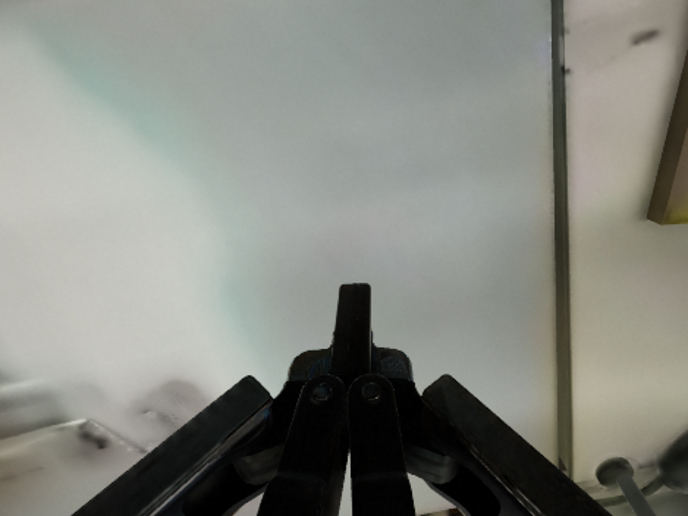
(1) How far away does the spot at <137, 107> sit from the point where this was shot? Answer in a sentence.
Solution: In camera coordinates, the spot at <137, 107> has a depth of 9.9 inches.
(2) How far is the spot at <361, 75> away from the spot at <650, 387>? Answer in a sentence.
Solution: The actual distance between the spot at <361, 75> and the spot at <650, 387> is close to 15.6 inches.
(3) What distance separates the spot at <361, 75> from the camera? Answer in a sentence.
Solution: The scene depth at the spot at <361, 75> is 9.3 inches.
